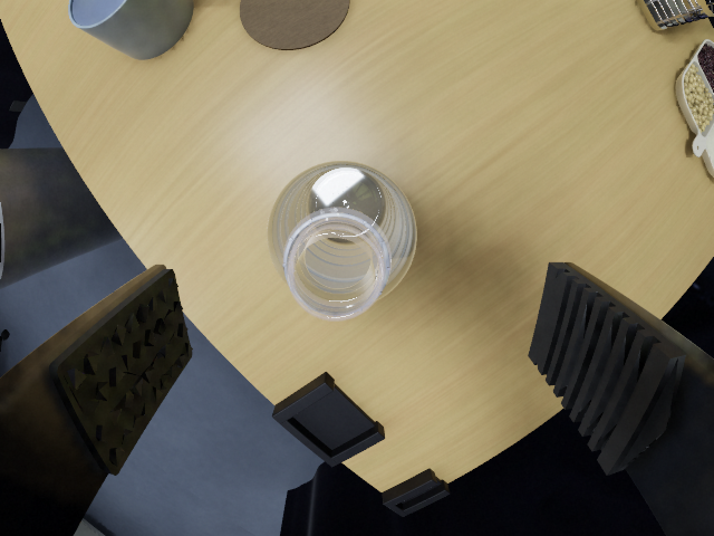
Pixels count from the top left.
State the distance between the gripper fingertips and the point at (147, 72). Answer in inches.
around 13.6 inches
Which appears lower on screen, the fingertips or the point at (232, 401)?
the point at (232, 401)
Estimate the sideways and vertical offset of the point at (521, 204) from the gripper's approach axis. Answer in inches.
right by 6.1 inches / down by 0.6 inches
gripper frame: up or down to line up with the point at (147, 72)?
up
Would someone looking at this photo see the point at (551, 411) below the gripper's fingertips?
yes
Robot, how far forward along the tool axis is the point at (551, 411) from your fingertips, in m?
around 0.220 meters
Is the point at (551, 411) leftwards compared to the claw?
no
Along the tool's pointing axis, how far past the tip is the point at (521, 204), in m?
around 0.240 meters
